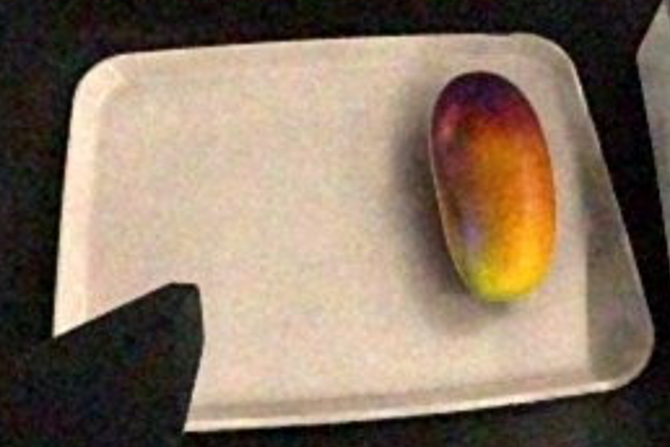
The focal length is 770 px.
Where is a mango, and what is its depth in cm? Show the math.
Location: (515, 237)
Endpoints: (436, 196), (552, 173)
Span in pixels = √((552 - 436)² + (196 - 173)²) = 118 px
True span ≈ 6.1 cm
Depth = focal length · true span / span in pixels = 770 · 6.1 / 118 = 39.8 cm
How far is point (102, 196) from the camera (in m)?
0.418
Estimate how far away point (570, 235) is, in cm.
43.0
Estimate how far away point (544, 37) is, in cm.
50.9
